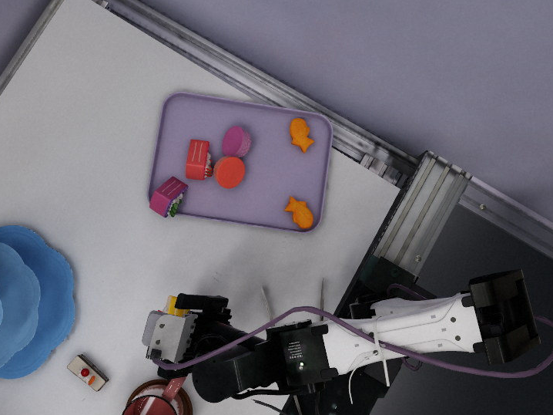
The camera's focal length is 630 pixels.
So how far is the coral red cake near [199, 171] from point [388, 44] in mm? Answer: 395 millimetres
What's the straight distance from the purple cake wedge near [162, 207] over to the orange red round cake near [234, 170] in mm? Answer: 140 millimetres
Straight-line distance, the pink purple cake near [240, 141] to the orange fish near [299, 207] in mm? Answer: 156 millimetres
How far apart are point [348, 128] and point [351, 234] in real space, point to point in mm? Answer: 217 millimetres
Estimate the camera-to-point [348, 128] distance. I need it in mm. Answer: 1222 millimetres
